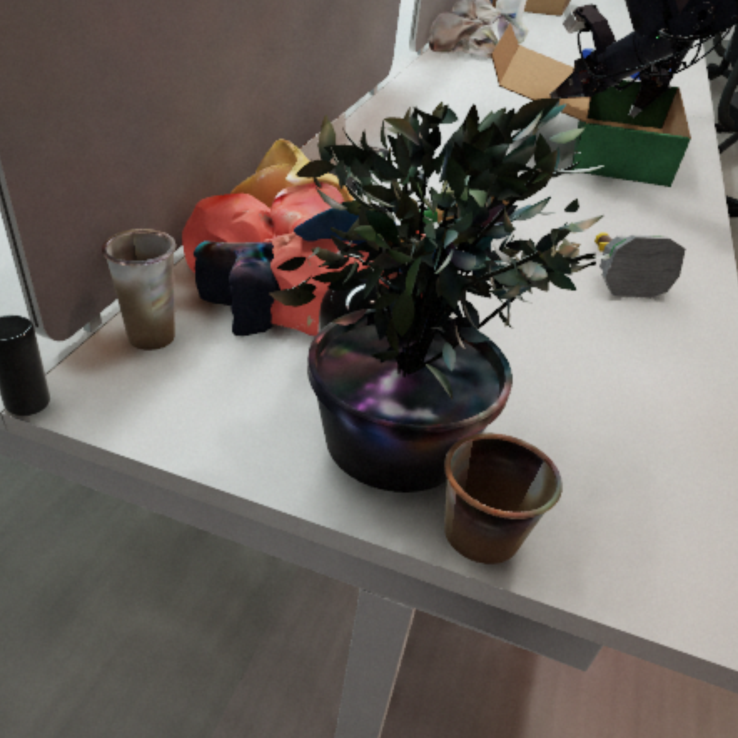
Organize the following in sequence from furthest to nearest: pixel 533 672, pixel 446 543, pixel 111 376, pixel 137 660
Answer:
pixel 533 672, pixel 137 660, pixel 111 376, pixel 446 543

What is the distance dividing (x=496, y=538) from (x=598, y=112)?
3.981 feet

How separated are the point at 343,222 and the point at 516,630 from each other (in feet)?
1.436

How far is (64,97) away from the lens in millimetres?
593

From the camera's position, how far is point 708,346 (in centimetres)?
82.1

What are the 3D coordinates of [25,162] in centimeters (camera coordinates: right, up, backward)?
(-30.1, 17.9, -56.5)

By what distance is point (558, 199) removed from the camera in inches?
44.59

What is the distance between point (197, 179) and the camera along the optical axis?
2.821 feet

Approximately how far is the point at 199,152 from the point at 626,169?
2.442 ft

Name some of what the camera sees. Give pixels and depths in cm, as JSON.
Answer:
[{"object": "crumpled bag", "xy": [475, 27], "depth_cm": 181.9}, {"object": "brown cup", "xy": [481, 520], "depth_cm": 49.1}, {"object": "plant", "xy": [391, 394], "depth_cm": 55.8}, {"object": "dark cloth", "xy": [241, 284], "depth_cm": 70.4}]

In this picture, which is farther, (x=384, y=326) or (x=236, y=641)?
(x=236, y=641)

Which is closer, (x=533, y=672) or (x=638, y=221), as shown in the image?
(x=638, y=221)

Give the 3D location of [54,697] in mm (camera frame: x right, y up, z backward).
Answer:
(-565, -589, -1088)

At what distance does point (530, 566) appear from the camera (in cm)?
53.3

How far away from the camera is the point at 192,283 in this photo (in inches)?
32.56

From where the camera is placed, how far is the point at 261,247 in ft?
2.478

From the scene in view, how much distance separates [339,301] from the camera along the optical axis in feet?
2.149

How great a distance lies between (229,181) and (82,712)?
0.931 m
